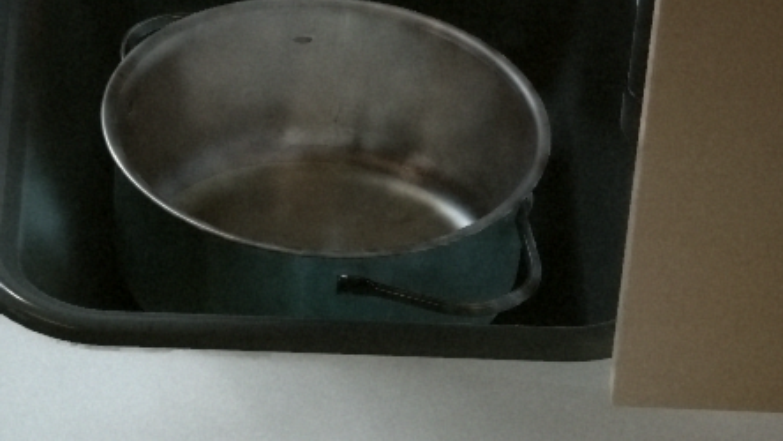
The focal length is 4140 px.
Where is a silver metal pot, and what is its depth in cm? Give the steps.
Location: (404, 138)
Opposite edges: (107, 149), (546, 165)
Size in pixels = sqrt((546 - 107)^2 + (165 - 149)^2) = 439 px
Physical size: about 11.6 cm
Depth = focal length * physical size / size in pixels = 4140 * 11.6 / 439 = 109.4 cm
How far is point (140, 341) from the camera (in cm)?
100.4
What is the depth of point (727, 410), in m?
1.004
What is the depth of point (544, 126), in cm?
111.5
